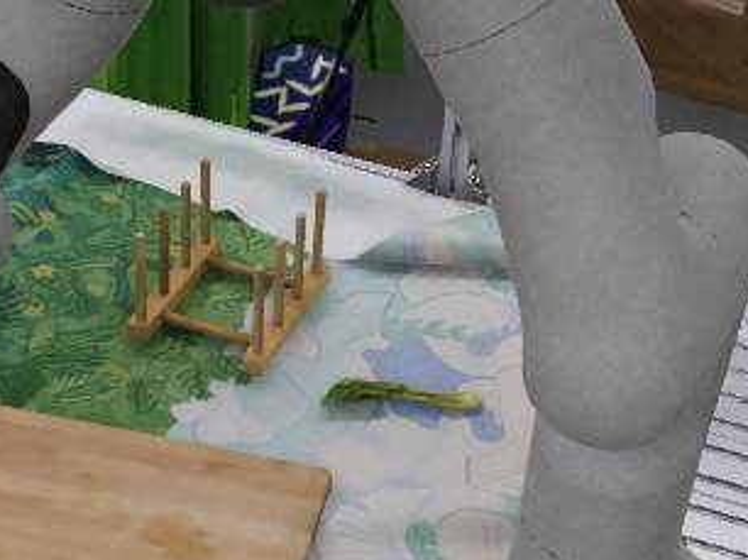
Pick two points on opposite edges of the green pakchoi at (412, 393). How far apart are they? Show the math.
True size ~ 13.5 cm
Edges: (330, 390), (483, 396)
Apparent size = sqrt((483 - 330)**2 + (396 - 390)**2) = 153 px
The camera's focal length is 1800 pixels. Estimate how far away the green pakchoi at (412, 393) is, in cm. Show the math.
Distance = focal length * true size / apparent size = 1800 * 13.5 / 153 = 158.8 cm
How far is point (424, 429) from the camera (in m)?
1.556
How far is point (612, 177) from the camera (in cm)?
99.5
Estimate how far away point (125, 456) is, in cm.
147.7
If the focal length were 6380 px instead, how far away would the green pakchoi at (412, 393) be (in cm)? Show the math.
Distance = focal length * true size / apparent size = 6380 * 13.5 / 153 = 562.9 cm
